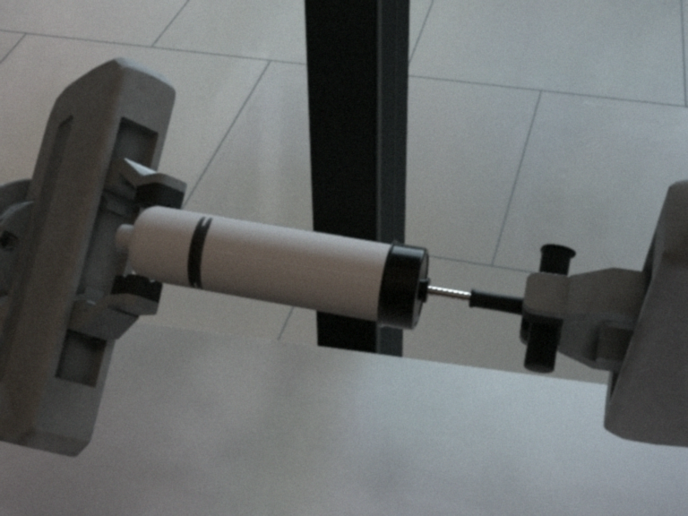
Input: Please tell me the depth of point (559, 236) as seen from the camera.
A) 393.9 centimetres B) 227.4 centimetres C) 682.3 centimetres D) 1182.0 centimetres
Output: B) 227.4 centimetres
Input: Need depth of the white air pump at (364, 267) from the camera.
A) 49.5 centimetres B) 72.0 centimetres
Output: A) 49.5 centimetres
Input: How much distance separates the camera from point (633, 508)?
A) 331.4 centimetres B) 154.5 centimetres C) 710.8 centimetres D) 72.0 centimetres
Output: D) 72.0 centimetres
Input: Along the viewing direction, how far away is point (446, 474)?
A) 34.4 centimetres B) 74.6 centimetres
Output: B) 74.6 centimetres
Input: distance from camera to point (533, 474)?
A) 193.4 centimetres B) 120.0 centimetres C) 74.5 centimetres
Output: C) 74.5 centimetres
